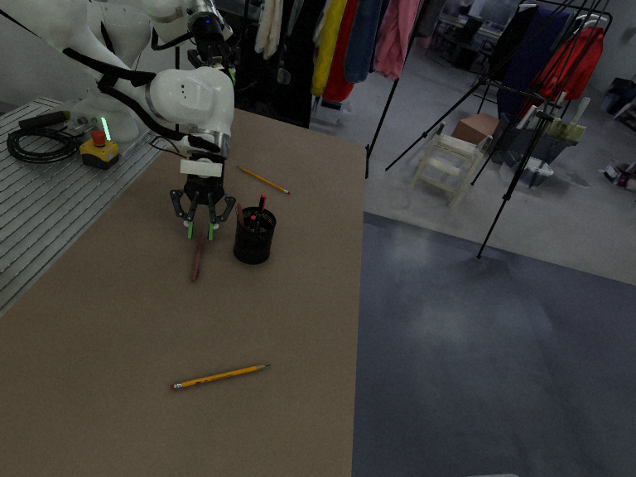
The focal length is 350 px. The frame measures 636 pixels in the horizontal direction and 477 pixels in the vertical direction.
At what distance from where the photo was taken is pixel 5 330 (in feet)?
1.82

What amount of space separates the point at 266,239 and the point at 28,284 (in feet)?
1.73

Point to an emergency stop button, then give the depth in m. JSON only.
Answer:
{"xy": [100, 149], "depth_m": 1.055}

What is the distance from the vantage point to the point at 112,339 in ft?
1.92

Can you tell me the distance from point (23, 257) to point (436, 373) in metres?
1.68

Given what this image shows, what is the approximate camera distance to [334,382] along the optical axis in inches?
24.58

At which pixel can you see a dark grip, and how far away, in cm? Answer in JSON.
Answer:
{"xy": [52, 121], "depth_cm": 113.1}

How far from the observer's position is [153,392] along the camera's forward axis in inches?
21.36

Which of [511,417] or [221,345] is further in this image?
[511,417]

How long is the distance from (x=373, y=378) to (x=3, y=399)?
139.7 centimetres

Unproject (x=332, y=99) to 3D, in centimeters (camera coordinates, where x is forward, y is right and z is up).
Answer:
(242.5, 10.0, 95.9)

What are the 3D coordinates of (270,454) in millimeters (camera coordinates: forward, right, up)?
(520, -71, -320)

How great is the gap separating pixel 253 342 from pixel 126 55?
0.94m

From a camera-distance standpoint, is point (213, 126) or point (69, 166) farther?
point (69, 166)

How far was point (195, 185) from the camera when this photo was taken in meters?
0.71

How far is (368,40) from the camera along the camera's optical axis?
81.70 inches

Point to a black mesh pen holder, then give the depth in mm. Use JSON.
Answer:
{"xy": [242, 243], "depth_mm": 739}

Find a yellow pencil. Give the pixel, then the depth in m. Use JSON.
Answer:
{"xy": [190, 383], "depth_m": 0.558}

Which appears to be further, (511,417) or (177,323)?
(511,417)

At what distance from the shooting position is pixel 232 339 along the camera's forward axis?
0.64 metres

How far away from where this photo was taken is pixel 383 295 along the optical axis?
201.8 cm
